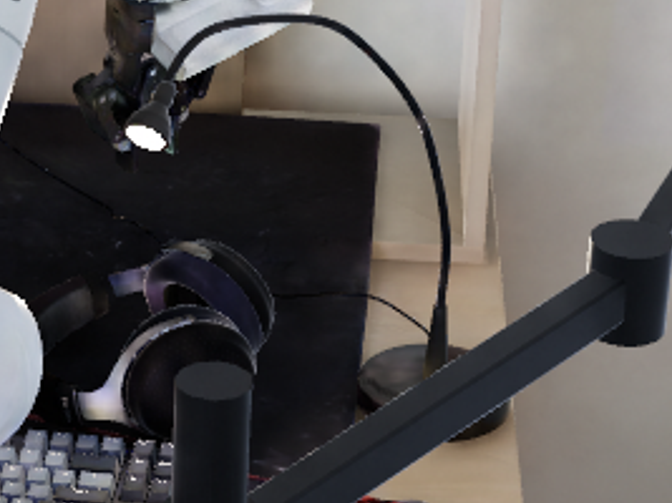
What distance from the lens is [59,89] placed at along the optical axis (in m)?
3.144

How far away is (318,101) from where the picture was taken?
126.21 inches

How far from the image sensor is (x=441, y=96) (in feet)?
10.511

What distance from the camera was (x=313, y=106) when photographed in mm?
3208

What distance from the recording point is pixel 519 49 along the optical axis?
318.2cm

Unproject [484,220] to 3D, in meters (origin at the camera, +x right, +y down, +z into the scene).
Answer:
(0.124, -0.026, 2.943)

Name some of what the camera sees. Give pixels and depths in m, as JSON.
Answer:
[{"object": "black gooseneck stand", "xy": [406, 363], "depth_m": 2.765}]

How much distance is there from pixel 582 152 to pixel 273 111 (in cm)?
29.0

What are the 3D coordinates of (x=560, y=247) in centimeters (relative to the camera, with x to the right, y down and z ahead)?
(20.8, -0.4, 327.5)

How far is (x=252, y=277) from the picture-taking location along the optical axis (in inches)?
107.80

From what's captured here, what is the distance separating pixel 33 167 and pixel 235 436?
157.7cm

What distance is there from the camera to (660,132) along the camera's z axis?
3220mm

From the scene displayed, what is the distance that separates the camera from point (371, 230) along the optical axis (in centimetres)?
296.0

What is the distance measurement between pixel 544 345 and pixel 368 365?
3.501 ft
